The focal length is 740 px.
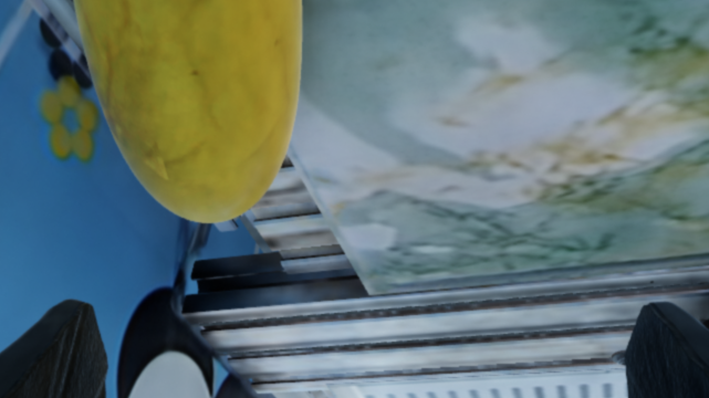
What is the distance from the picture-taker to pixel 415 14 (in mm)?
197

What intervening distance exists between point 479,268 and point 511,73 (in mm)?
102

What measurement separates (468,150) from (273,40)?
9.6 cm

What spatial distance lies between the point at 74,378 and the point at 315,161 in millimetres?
157

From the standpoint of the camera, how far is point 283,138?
0.188m

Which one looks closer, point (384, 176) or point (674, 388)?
point (674, 388)

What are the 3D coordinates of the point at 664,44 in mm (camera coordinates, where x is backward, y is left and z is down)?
(-197, -83, -41)

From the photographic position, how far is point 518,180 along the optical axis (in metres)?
0.246

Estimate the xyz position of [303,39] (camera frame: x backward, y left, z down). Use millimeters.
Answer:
(-207, 14, -44)

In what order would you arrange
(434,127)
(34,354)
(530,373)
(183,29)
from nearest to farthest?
(34,354) → (183,29) → (434,127) → (530,373)

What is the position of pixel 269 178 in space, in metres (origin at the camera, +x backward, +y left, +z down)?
(-0.197, 0.023, -0.005)

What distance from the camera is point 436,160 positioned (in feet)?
0.793

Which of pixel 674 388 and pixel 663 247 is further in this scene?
pixel 663 247

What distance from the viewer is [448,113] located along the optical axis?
0.224 meters

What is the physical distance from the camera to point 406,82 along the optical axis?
216 millimetres

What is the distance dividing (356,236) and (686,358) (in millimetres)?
197

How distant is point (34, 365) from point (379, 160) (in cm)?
16.8

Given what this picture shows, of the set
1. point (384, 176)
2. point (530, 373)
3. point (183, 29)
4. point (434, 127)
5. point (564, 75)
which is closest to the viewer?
point (183, 29)

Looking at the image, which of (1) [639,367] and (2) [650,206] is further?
(2) [650,206]

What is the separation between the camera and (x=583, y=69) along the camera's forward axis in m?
0.206

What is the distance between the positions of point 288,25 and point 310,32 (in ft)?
0.141

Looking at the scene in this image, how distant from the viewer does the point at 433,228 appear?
271 millimetres

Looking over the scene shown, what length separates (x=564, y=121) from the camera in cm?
22.3
